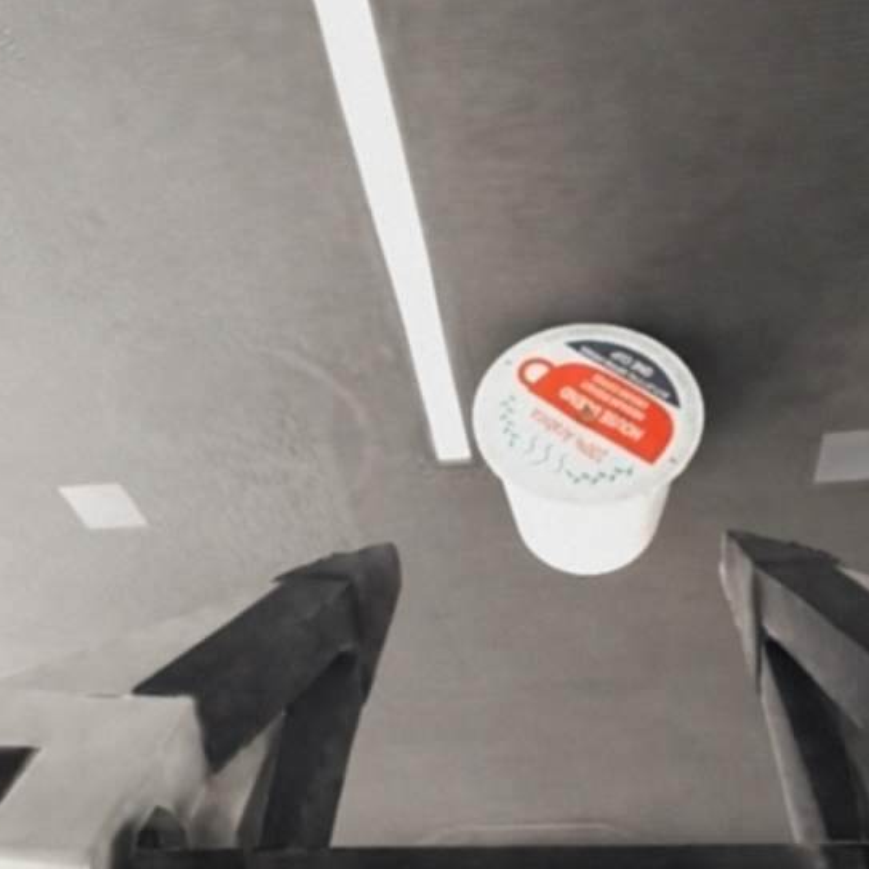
**what depth is the white coffee capsule at
(A) 10.8 in (B) 15.7 in (C) 7.5 in**
C

**Check whether the width of the white coffee capsule is under 3 in.
(A) Yes (B) No**
A

